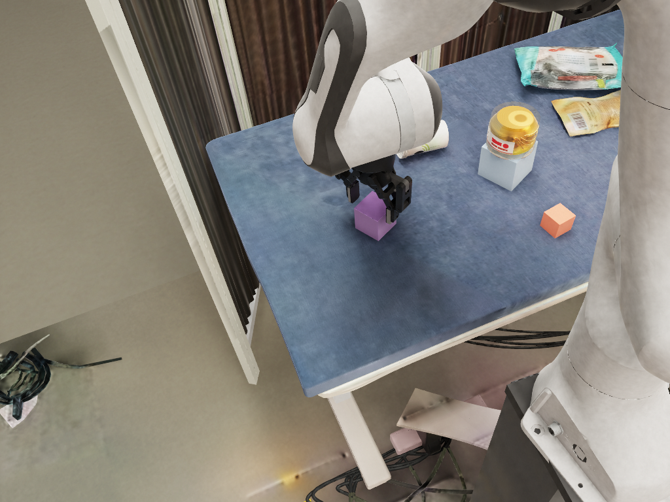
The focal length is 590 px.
<question>What's the depth of the spot at x=584, y=212 in this frame? Give it in cm. Roughly is fine.</question>
<answer>100 cm.</answer>
<question>Estimate the distance from the camera to the spot at x=538, y=336. Give it in cm. Roughly is fine.</question>
<answer>166 cm.</answer>
<question>Say the depth of the orange pouch located at x=582, y=110. Give it in cm. Roughly is fine.</question>
<answer>114 cm.</answer>
<question>So how far is the blue box located at x=500, y=172 from the orange pouch located at x=582, y=110? Give it in cm. Roughly is fine.</question>
<answer>25 cm.</answer>
<question>Answer this for the image: the spot at x=658, y=117 closer to the camera than the orange cube located at x=563, y=223? Reply YES or NO.</question>
<answer>YES.</answer>
